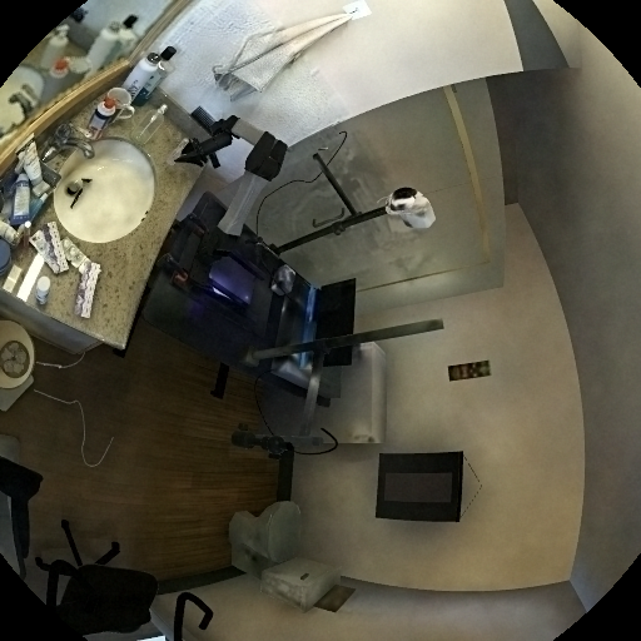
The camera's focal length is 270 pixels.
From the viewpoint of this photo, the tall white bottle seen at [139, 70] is 450 mm away.
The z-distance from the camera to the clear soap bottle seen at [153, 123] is 601 mm.
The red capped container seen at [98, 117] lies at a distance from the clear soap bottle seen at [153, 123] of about 199 mm.
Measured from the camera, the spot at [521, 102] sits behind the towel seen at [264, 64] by 413 mm.
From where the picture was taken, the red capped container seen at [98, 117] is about 438 mm away.
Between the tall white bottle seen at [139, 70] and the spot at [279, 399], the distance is 2223 mm.
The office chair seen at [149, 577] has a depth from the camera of 654 mm.
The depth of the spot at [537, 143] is 1073 mm.
